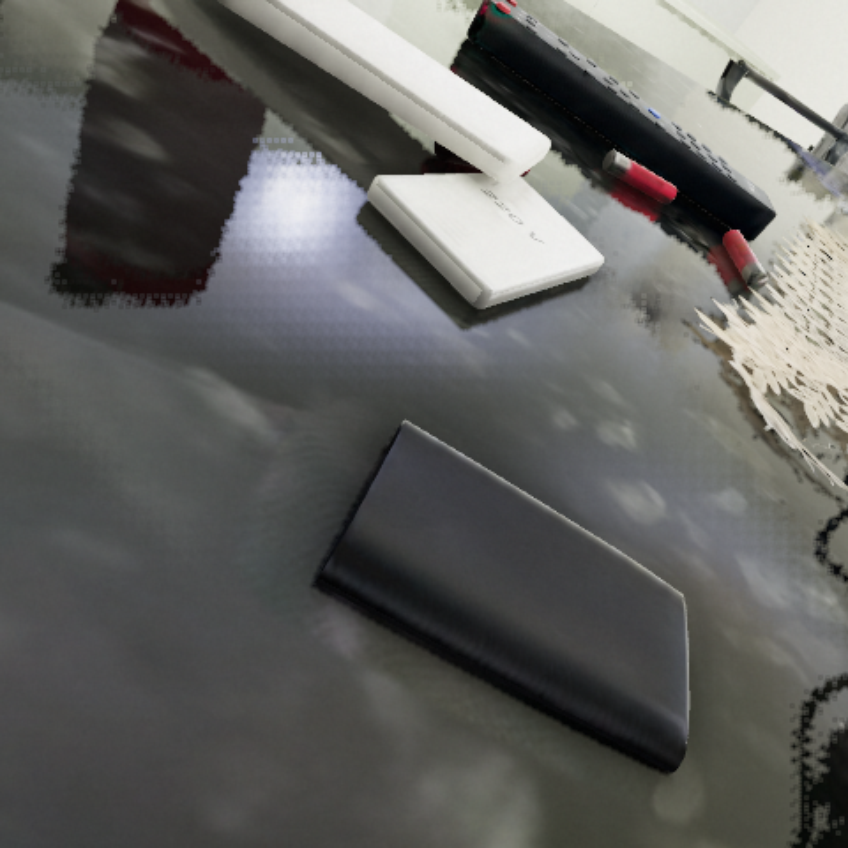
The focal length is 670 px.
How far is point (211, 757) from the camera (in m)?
0.082
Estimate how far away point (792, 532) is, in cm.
19.9
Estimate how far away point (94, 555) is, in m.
0.090
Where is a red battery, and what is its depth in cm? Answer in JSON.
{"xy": [642, 175], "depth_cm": 34.2}
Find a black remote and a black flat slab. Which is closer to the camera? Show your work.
Black remote: at (659, 138), depth: about 37.7 cm
Black flat slab: at (414, 548), depth: about 11.0 cm
Compare the depths: 11.0 < 37.7
Answer: black flat slab
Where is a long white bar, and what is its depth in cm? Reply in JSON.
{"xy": [479, 138], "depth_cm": 21.1}
